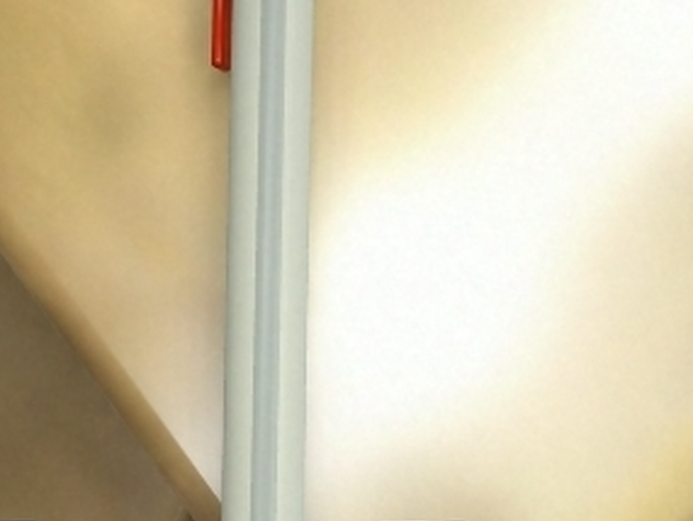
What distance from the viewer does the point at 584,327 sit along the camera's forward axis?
169mm

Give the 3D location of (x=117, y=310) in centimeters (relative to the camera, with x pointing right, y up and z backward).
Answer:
(-2.4, -0.5, -17.1)

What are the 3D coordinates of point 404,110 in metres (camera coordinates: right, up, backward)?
(0.006, 0.015, -0.173)

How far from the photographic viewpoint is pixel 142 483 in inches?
18.68

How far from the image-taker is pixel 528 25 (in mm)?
174

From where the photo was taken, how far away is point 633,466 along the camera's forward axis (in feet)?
0.549

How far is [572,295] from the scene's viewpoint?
17.0cm

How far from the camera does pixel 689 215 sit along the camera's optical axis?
171mm

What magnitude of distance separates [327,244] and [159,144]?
0.80 inches

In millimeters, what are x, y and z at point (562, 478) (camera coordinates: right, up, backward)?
(22, -22, -167)

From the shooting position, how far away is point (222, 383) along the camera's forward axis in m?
0.170

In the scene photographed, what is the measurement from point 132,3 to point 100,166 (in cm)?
1.8

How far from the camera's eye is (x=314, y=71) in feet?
0.570

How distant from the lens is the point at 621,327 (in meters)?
0.169
